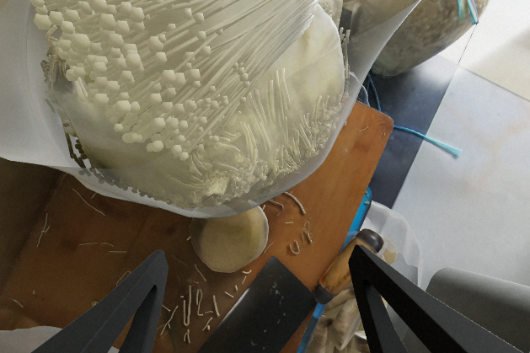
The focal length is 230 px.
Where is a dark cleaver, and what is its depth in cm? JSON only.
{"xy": [287, 307], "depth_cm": 28.5}
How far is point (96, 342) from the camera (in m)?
0.063
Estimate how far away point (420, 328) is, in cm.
6.9
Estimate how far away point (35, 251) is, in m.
0.287
